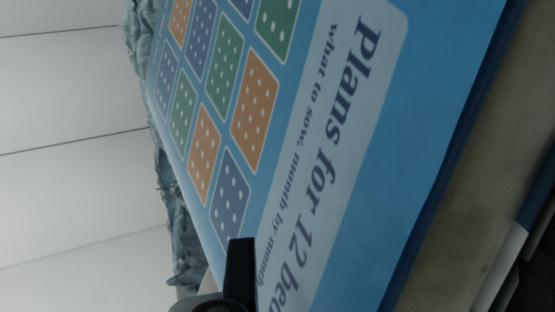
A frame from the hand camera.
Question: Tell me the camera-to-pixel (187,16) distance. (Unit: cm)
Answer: Approximately 27.0cm.

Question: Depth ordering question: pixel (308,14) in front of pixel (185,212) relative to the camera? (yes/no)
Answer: Yes.

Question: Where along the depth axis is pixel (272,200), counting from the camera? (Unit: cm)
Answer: Approximately 18.2cm.

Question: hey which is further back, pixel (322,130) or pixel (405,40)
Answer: Pixel (322,130).

